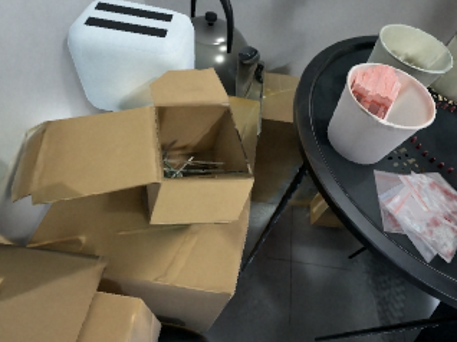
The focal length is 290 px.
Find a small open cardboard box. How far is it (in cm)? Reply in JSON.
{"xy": [186, 104], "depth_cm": 38.4}
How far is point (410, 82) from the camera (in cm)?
36.3
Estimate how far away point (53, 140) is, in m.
0.331
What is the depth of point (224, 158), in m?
0.425
